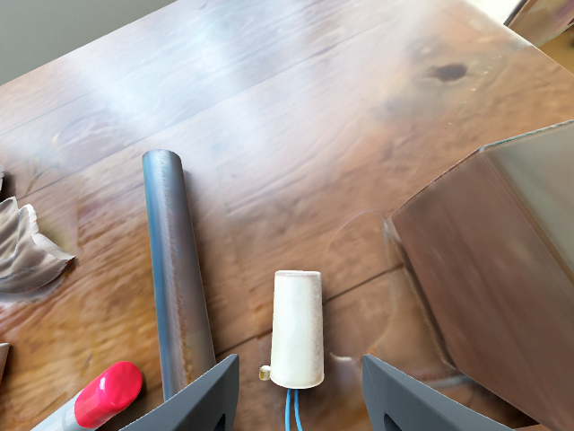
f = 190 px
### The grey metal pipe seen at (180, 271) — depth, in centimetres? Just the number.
11.4

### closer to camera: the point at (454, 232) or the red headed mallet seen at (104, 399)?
point at (454, 232)

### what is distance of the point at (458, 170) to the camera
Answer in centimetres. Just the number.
6.3

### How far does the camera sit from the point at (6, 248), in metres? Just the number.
0.147

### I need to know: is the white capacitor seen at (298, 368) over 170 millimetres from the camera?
No

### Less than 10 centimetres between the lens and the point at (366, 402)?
Yes

